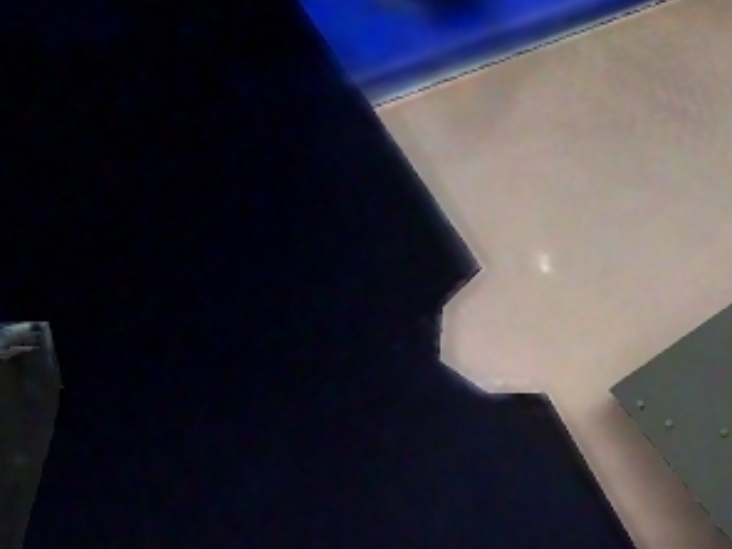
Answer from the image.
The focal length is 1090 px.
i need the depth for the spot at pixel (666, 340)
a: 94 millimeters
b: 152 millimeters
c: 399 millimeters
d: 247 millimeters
d

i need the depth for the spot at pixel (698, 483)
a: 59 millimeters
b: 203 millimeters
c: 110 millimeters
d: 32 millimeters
b

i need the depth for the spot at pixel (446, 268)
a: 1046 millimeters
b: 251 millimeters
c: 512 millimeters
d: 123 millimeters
b

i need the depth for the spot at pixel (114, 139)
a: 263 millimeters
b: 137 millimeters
a

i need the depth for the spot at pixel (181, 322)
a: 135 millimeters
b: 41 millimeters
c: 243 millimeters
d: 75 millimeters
c

